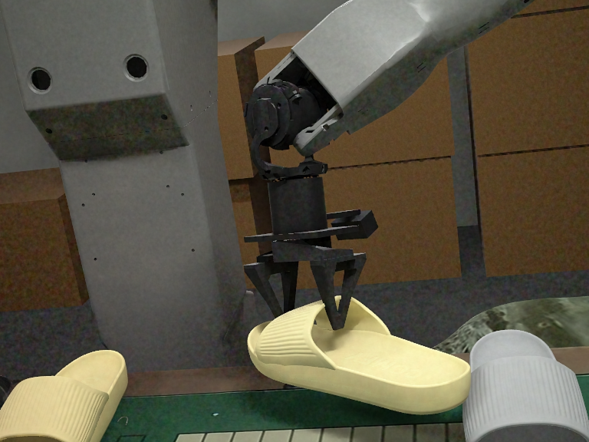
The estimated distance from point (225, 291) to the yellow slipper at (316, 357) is 37.0 cm.
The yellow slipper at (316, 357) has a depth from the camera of 82.0 cm.
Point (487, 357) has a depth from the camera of 91.8 cm.
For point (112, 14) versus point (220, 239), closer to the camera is point (112, 14).
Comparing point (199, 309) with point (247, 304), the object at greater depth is point (247, 304).
